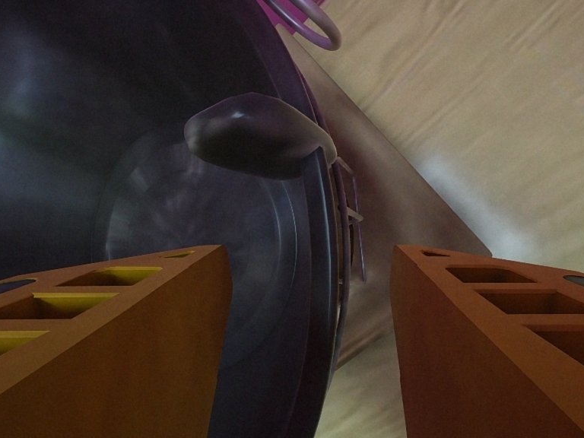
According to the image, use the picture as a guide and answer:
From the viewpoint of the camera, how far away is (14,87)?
0.177 m

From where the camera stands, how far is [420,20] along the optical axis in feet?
0.677

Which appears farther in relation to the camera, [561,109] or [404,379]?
[561,109]

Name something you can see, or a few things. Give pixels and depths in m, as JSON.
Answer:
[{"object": "wire stand", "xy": [341, 194], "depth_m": 0.092}]

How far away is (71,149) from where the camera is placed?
0.202 m

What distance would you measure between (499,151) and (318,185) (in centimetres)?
16.8

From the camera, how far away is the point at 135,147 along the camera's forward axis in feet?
0.680

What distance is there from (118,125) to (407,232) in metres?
0.180

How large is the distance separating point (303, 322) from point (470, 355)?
0.082 metres

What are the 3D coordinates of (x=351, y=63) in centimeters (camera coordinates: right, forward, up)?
(4.4, 22.7, 11.1)

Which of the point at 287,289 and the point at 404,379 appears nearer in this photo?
the point at 404,379

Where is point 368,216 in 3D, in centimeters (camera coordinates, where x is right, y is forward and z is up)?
(4.8, 19.5, 0.2)

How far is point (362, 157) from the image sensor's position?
0.197 m

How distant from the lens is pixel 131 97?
0.604 feet

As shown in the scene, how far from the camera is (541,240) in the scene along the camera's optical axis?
6.85 inches

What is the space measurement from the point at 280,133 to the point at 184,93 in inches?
5.19

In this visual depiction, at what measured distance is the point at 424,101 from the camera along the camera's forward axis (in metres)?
0.204

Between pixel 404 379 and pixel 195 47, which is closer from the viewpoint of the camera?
pixel 404 379
